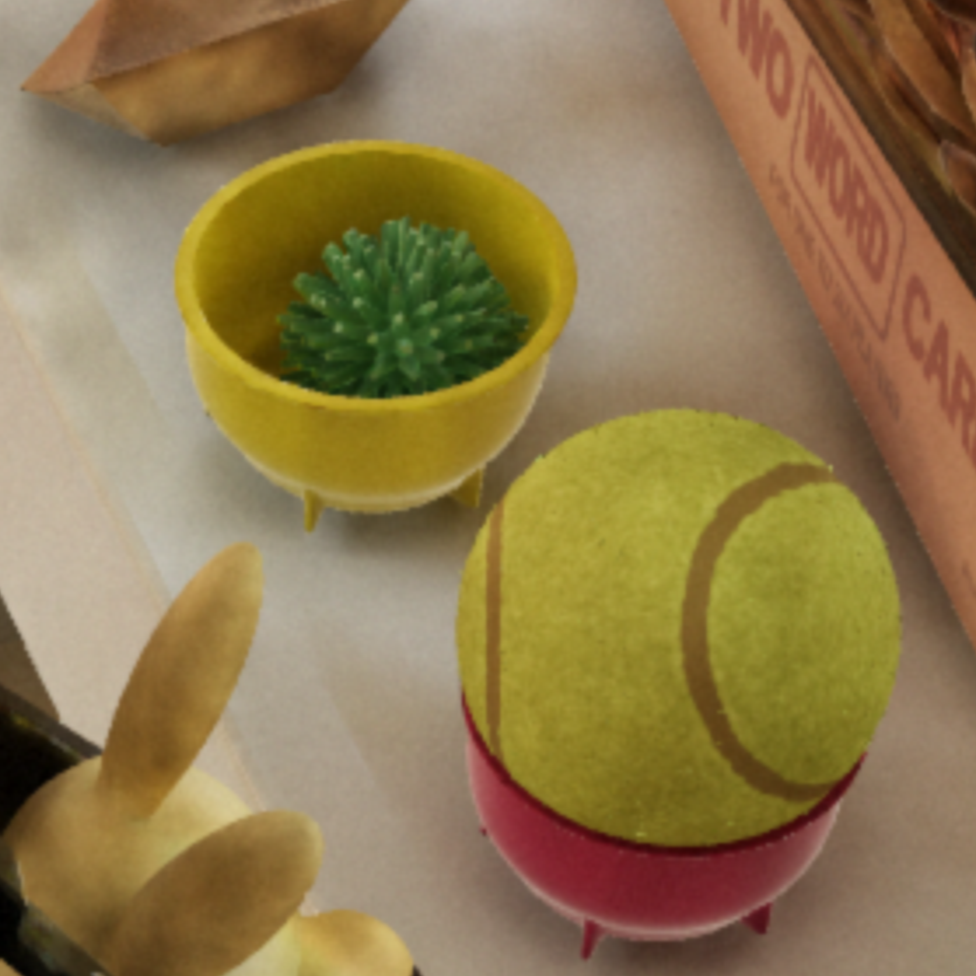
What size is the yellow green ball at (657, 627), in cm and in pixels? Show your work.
Real span ≈ 6.3 cm
Endpoints: (455, 627), (898, 627)
Span in pixels = 898 - 455 = 443 px
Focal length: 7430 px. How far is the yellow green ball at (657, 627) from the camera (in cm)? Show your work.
Depth = focal length × real span / span in pixels = 7430 × 6.3 / 443 = 105.7 cm
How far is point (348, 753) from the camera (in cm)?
111.7
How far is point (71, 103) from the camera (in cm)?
119.4
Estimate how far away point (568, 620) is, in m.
1.042
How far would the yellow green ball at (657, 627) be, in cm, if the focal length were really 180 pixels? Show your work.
Depth = focal length × real span / span in pixels = 180 × 6.3 / 443 = 2.6 cm
